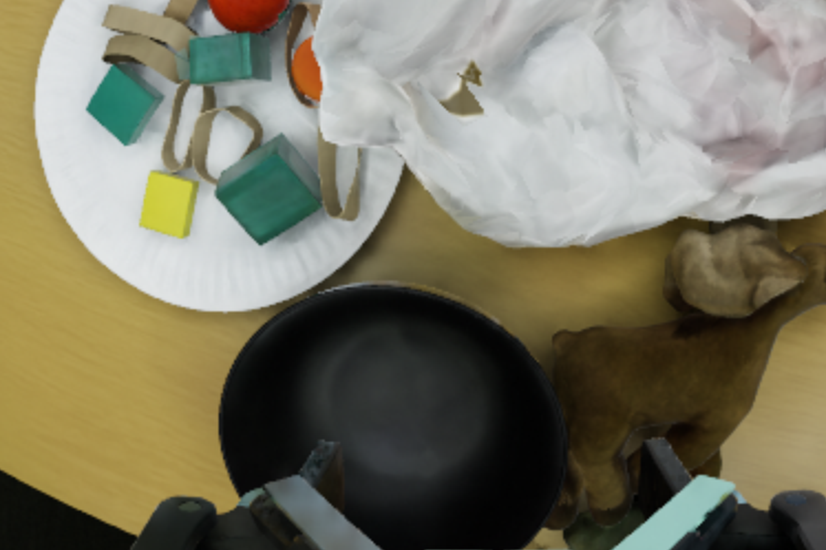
Input: Left or right: which way must the jaws travel to line up with the green block at pixel (261, 184)?
Output: left
Input: How much distance separates the camera from the rubber band at pixel (197, 160)?
Output: 0.362 m
Input: Is the rubber band at pixel (197, 160) positioned to the left or right of the gripper in this frame?
Output: left
Input: Report the rubber band at pixel (197, 160)'s offset above or below the gripper's aim line in the gripper's frame.
Output: up: 0.088 m
Input: Say the move that gets the fingers lined up with the spot at (553, 69).
Output: right: 0.030 m, up: 0.129 m
Input: In this image, how far are the gripper's fingertips from the spot at (705, 301)?
Output: 0.167 m
Input: Would you say the spot at (813, 208) is less than 0.3 m from the gripper's fingertips?
Output: yep
